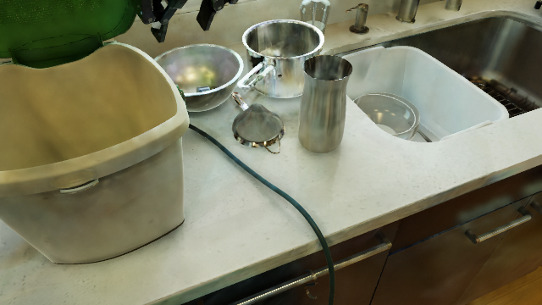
Please report the distance between the lens and the tall steel container at (331, 92). Round it.
=> 61 centimeters.
Where along the depth axis is the cabinet at (450, 250), counting from the camera? Round it.
=> 89 centimeters.
State how much farther from the camera the spot at (528, 5) is than the spot at (363, 263). Round it.
=> 43 centimeters.
How far does the power cable at (240, 162) sit from the tall steel container at (331, 92)? Round it.
=> 20 centimeters.
